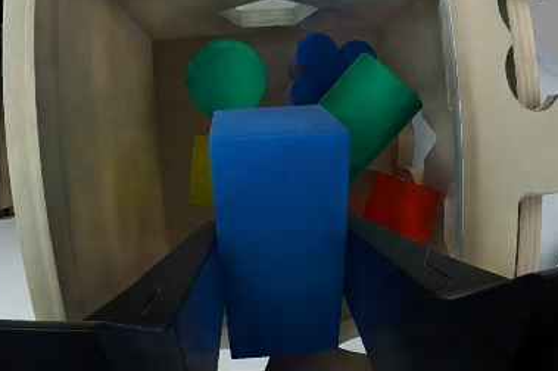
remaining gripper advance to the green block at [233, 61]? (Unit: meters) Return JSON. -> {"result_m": 0.054}
